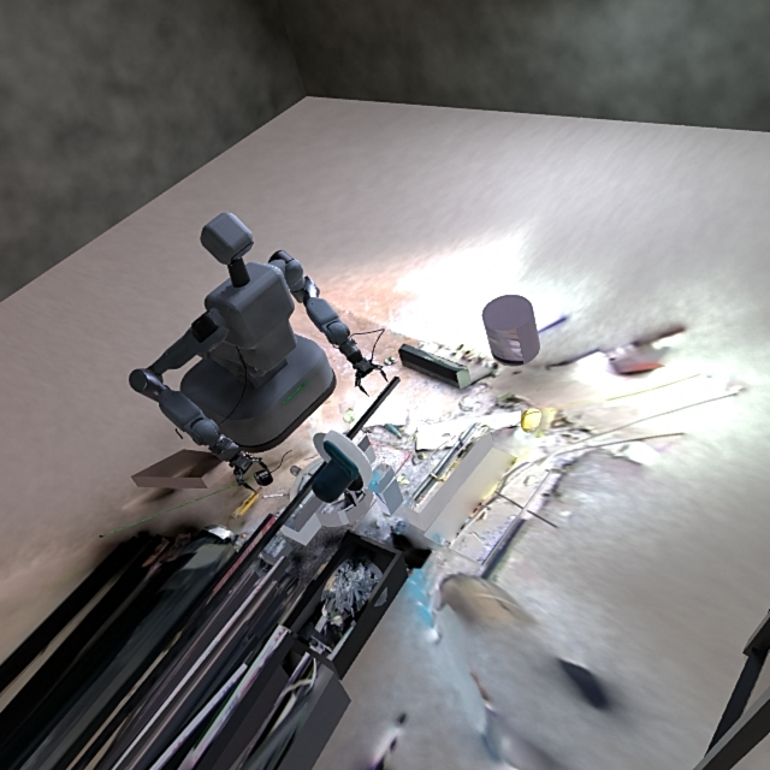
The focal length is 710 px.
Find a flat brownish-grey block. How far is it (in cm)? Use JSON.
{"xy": [193, 462], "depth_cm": 313.6}
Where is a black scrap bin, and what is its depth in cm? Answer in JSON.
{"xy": [365, 574], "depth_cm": 244.7}
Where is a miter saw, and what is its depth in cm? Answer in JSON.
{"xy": [347, 478], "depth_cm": 247.2}
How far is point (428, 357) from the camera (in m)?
3.237
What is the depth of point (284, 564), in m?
2.651
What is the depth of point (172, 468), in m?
3.138
